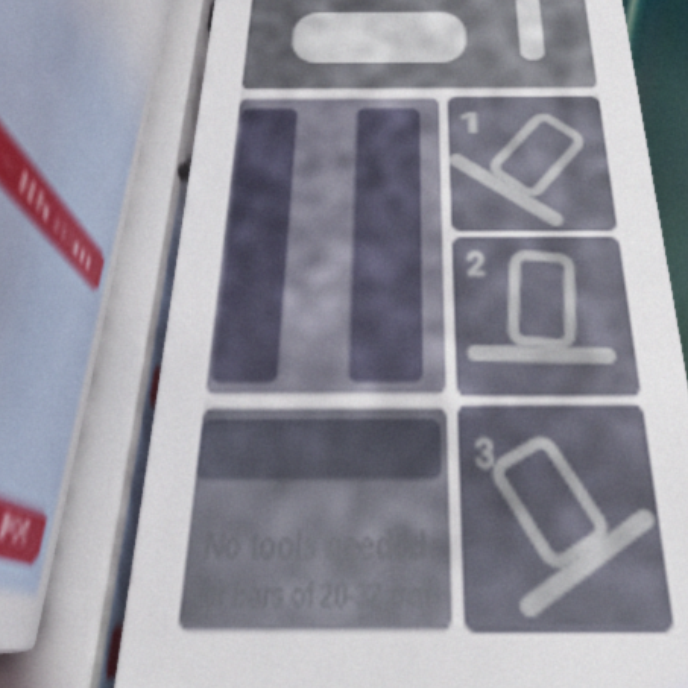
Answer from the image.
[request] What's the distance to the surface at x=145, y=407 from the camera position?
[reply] 3.5in
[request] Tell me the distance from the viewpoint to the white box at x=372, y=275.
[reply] 3.5in
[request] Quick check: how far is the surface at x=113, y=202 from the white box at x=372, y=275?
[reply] 1.4in
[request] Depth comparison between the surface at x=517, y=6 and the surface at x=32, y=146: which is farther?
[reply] the surface at x=517, y=6
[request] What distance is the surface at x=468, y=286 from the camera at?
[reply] 3.4in
